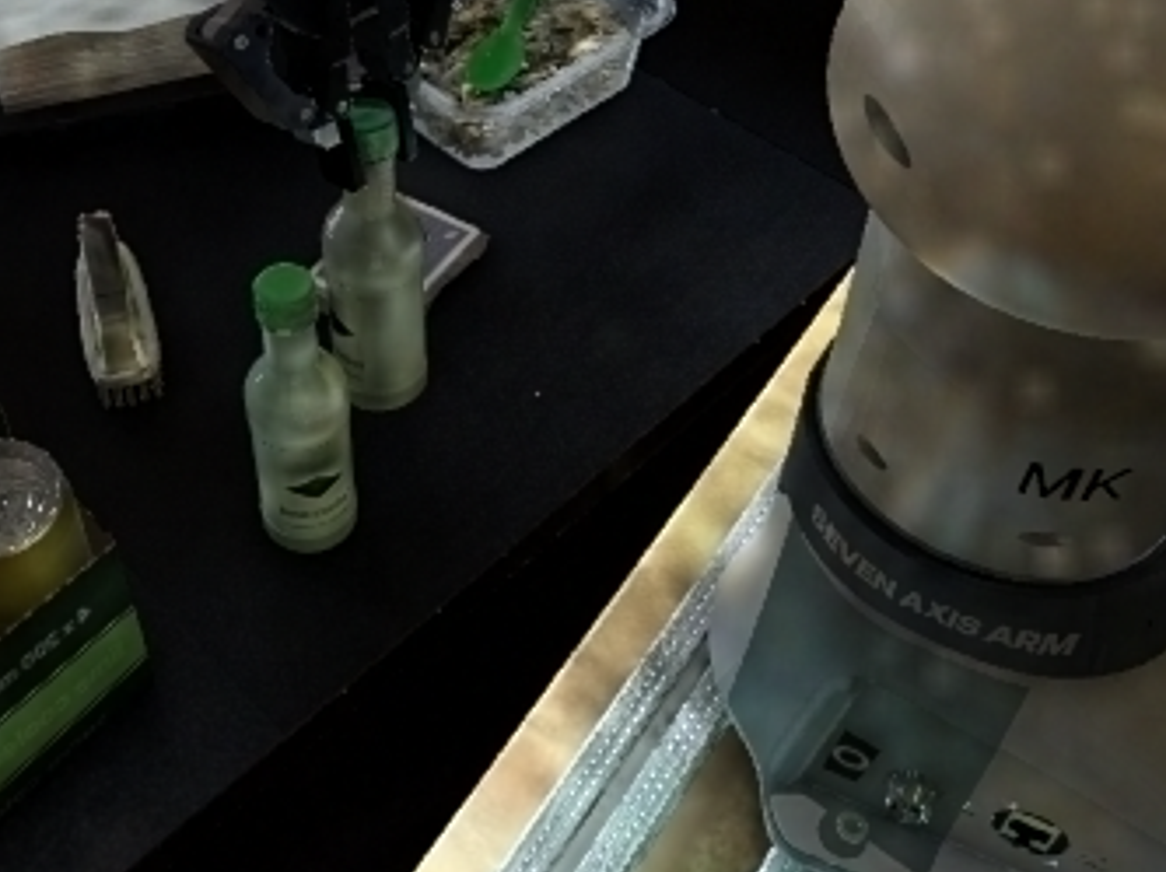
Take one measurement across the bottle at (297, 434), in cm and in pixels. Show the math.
Physical size ~ 4.5 cm
Edges: (252, 442), (349, 426)
Size in pixels = sqrt((349 - 252)**2 + (442 - 426)**2) = 98 px
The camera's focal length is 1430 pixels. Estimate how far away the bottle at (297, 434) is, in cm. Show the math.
Depth = focal length * physical size / size in pixels = 1430 * 4.5 / 98 = 65.7 cm
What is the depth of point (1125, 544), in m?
0.40
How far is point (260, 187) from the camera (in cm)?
88.9
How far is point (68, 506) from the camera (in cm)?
55.1
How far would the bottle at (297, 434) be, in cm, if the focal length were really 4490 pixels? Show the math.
Depth = focal length * physical size / size in pixels = 4490 * 4.5 / 98 = 206.2 cm
